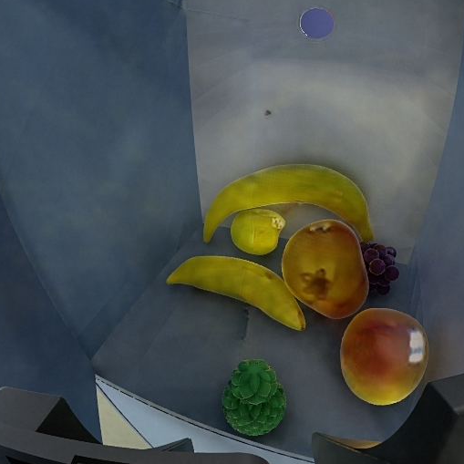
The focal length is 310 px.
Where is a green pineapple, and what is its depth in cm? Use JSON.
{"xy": [244, 395], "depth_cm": 15.7}
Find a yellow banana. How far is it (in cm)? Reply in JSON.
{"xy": [324, 180], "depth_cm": 27.1}
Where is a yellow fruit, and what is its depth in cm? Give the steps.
Pixel: (260, 288)
Opposite edges: (237, 298), (250, 261)
Apparent span = √((250 − 237)² + (298 − 261)²) = 39 px
Physical span ≈ 3.5 cm
Depth = focal length × physical span ÷ apparent span = 310 × 3.5 ÷ 39 = 27.8 cm
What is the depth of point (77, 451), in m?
0.035
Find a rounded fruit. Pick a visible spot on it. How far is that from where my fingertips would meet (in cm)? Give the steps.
Where the fingertips would meet: pixel (252, 443), depth ≈ 14.3 cm
Rounded fruit: pixel (318, 262), depth ≈ 22.7 cm
Forward = object depth − fingertip depth = 22.7 − 14.3 = 8.4 cm
Right of the fingertips ≈ 5.0 cm
Down from the fingertips ≈ -9.5 cm
Straight-line distance = √(forward² + right² + down²) = √(8.4² + 5.0² + (-9.5)²) = 13.6 cm
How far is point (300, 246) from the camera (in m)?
0.237
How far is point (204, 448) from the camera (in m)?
0.252
